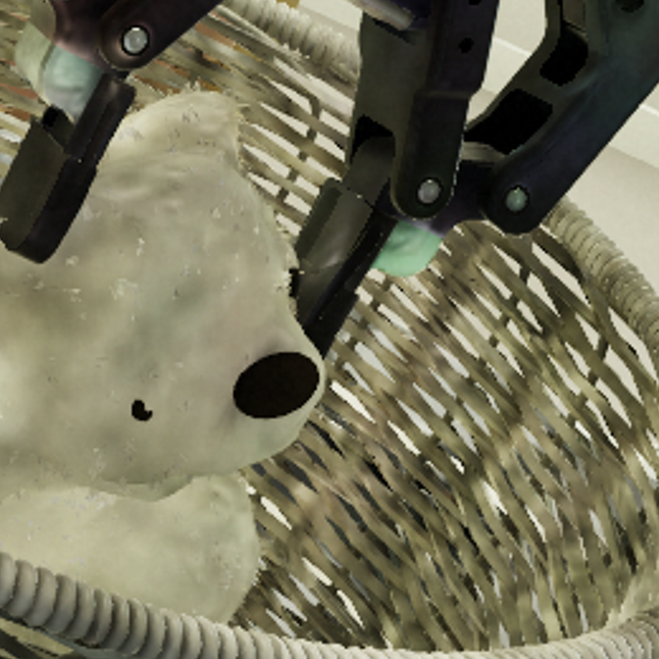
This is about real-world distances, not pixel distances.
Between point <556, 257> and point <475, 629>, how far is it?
8.5 centimeters

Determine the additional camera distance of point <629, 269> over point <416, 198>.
8.5 centimeters

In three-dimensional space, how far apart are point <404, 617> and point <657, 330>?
9.3 centimeters

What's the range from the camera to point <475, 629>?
64.1 centimeters

